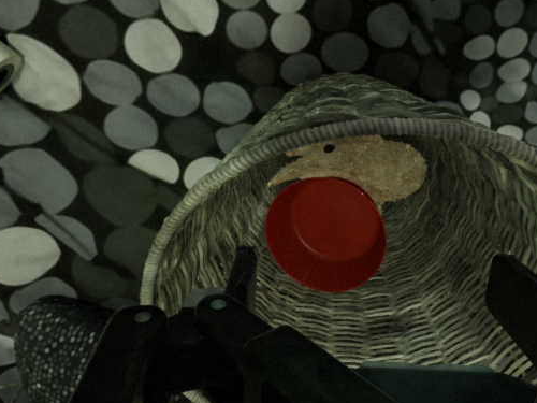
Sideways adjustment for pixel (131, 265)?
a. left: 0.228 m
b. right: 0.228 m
a.
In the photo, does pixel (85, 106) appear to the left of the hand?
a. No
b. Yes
b.
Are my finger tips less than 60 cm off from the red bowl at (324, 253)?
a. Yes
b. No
a.
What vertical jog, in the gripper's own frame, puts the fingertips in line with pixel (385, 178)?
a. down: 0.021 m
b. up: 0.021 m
a.
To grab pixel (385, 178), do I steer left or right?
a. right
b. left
a.
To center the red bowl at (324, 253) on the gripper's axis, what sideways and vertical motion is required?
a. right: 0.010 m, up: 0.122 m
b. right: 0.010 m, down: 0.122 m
b.
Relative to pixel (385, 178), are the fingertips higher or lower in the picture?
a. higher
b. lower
b.
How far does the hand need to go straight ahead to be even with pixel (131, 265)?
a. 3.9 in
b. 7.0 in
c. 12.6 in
c.
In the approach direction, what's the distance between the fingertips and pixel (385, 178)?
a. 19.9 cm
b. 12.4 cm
a.
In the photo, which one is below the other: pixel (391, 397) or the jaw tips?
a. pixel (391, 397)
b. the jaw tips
a.
